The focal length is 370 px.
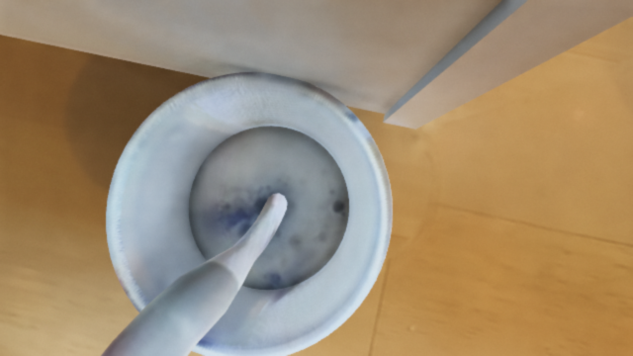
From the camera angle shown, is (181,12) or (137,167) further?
(137,167)

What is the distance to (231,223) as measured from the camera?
244mm

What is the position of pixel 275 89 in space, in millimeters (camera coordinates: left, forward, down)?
(19, 172, -41)

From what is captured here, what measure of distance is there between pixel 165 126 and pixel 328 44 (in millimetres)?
92

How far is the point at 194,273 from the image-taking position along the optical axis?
16.0 cm

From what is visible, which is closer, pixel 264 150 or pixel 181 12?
pixel 181 12

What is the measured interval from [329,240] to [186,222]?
0.094 meters

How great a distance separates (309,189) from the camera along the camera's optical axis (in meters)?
0.246

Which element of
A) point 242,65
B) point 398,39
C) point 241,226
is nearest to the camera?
point 398,39

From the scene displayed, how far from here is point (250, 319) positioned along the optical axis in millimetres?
194

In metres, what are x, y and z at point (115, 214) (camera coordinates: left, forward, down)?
(0.089, 0.163, 0.016)

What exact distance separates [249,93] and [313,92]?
1.31 inches

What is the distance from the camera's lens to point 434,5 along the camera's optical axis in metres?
0.085

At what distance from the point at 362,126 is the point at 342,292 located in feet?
0.260

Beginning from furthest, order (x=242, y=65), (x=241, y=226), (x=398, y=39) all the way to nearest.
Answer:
1. (x=241, y=226)
2. (x=242, y=65)
3. (x=398, y=39)

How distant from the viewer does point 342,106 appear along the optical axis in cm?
16.7

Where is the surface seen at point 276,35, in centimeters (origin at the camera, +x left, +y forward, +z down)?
(1.3, 12.1, -4.7)

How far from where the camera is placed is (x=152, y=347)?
0.430 ft

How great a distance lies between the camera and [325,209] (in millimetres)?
246

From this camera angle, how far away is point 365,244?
18.3 centimetres

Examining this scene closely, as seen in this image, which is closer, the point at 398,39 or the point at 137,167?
the point at 398,39

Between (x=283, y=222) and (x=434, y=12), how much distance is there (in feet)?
0.584

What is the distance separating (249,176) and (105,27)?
121 mm
